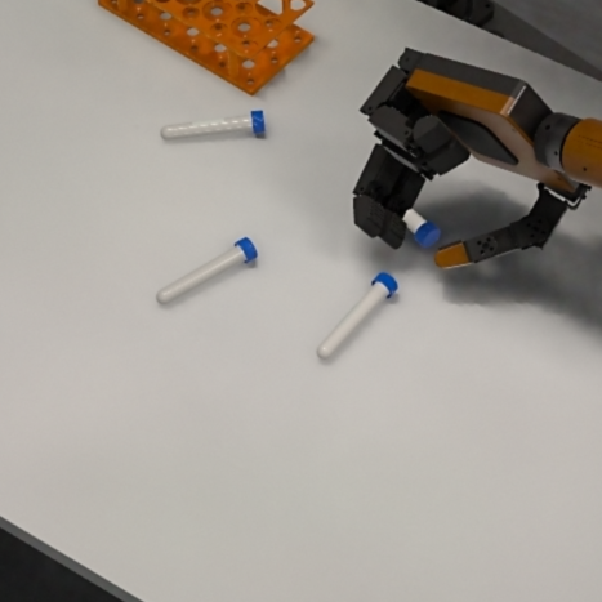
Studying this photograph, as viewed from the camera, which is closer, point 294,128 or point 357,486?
point 357,486

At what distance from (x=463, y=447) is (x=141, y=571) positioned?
286mm

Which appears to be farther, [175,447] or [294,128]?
[294,128]

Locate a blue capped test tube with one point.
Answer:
[178,133]

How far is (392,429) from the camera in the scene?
1.325 m

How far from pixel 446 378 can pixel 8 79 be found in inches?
21.63

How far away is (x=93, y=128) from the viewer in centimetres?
152.9

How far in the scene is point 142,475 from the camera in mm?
1303

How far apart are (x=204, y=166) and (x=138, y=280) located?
0.144 meters

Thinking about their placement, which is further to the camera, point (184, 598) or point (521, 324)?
point (521, 324)

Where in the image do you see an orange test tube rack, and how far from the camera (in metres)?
[258, 21], 1.538 metres

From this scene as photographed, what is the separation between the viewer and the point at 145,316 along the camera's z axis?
1.397 meters

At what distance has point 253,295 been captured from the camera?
1.409m

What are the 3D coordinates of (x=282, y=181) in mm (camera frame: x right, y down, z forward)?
(-17, -113, 1486)

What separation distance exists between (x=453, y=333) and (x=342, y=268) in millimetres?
120

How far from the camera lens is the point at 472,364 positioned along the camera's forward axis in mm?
1362

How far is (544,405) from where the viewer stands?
1.337 metres

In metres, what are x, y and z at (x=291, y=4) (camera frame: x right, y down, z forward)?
(-0.009, -0.305, 1.624)

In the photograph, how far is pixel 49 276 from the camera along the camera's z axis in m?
1.425
